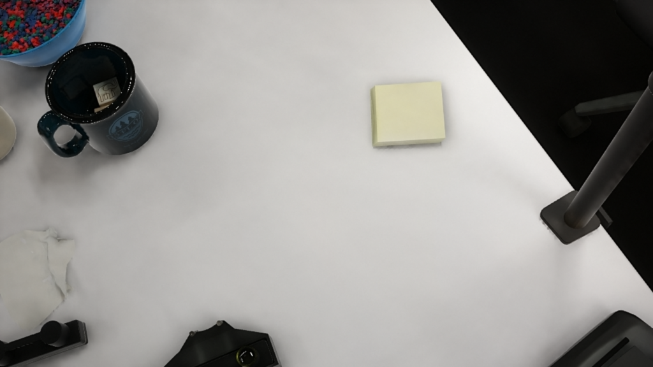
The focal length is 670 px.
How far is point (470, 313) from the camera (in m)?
0.698
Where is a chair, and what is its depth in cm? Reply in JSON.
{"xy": [567, 122], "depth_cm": 155.6}
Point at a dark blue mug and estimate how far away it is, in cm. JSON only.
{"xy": [76, 72], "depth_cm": 78.3}
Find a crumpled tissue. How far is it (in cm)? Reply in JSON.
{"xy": [26, 278], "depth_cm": 76.1}
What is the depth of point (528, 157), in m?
0.758
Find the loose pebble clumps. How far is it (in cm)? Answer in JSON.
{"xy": [14, 27], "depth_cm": 85.2}
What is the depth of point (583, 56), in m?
1.676
